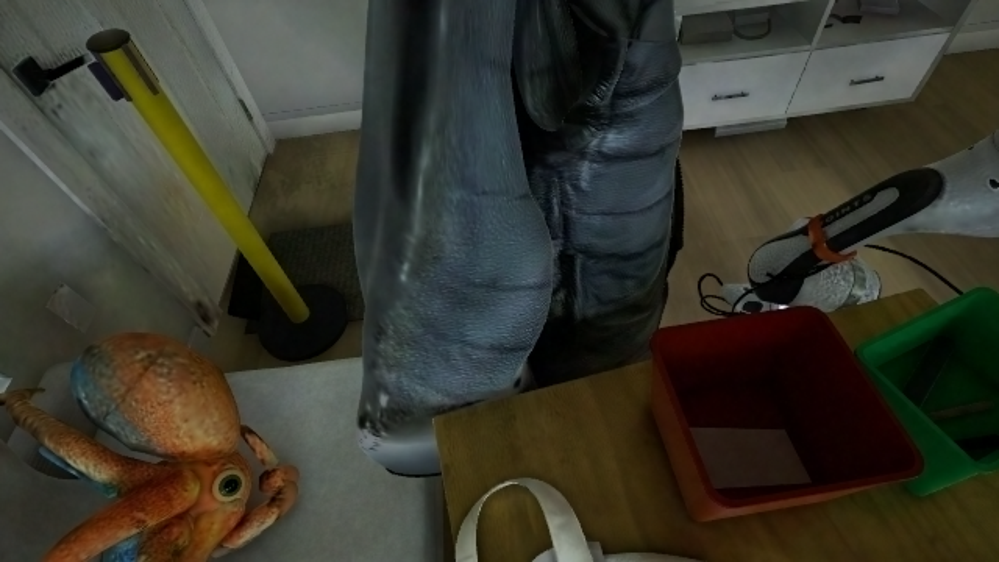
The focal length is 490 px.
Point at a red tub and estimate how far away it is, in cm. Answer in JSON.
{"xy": [740, 384], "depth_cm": 44.0}
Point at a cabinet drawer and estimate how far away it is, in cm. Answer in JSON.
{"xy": [720, 86], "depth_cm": 184.9}
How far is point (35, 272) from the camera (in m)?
1.087
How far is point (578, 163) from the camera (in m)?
0.400
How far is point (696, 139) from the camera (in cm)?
213.6
